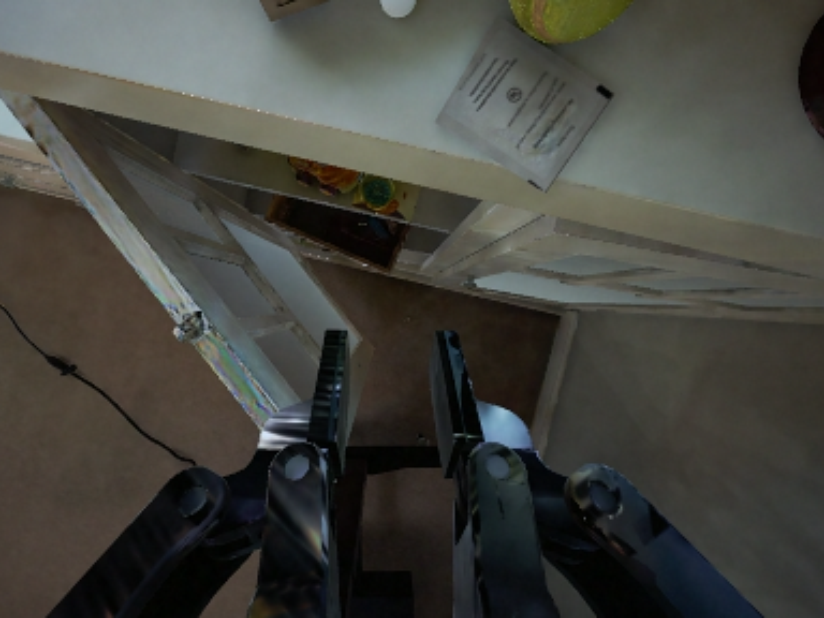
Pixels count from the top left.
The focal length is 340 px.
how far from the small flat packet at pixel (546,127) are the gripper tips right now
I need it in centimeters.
15.8
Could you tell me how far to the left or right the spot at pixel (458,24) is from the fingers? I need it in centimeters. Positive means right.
4.0
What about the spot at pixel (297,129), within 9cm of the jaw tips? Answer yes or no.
no
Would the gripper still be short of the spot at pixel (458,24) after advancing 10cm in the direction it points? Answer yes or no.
yes
